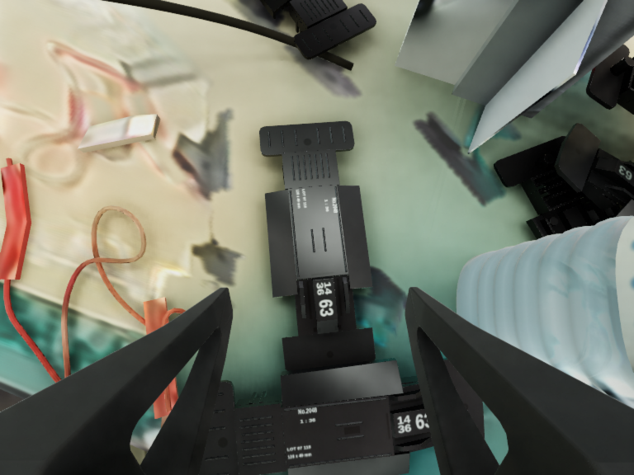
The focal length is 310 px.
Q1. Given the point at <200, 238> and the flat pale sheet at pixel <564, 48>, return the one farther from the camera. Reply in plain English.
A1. Looking at the point at <200, 238> and the flat pale sheet at pixel <564, 48>, the one further back is the point at <200, 238>.

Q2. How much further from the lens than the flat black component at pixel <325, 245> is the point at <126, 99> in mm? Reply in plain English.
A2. Depth-wise, the point at <126, 99> exceeds the flat black component at pixel <325, 245> by 28 mm.

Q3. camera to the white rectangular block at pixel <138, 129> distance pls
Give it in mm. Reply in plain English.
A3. Along the camera's viewing axis, the white rectangular block at pixel <138, 129> is 169 mm out.

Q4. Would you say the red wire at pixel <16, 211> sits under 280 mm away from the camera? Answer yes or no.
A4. yes

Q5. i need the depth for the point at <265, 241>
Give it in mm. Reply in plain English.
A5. Along the camera's viewing axis, the point at <265, 241> is 165 mm out.

